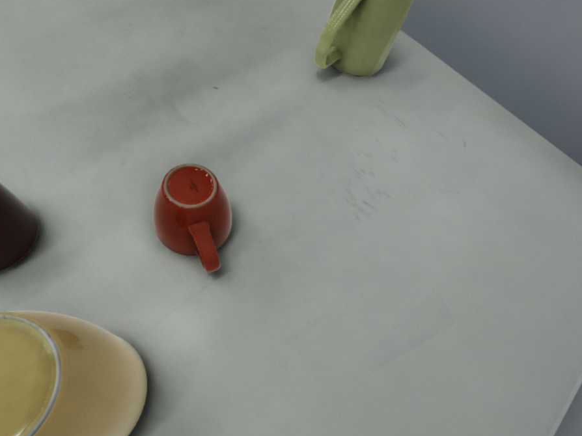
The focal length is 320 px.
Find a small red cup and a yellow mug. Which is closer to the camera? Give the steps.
Small red cup: at (178, 213), depth ≈ 22.1 cm
Yellow mug: at (2, 380), depth ≈ 12.2 cm
Comparison: 12.2 < 22.1
Closer to the camera: yellow mug
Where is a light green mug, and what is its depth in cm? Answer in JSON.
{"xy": [360, 34], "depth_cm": 34.2}
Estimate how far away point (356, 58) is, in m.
0.36
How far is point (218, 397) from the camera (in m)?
0.22
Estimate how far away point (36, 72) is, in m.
0.32
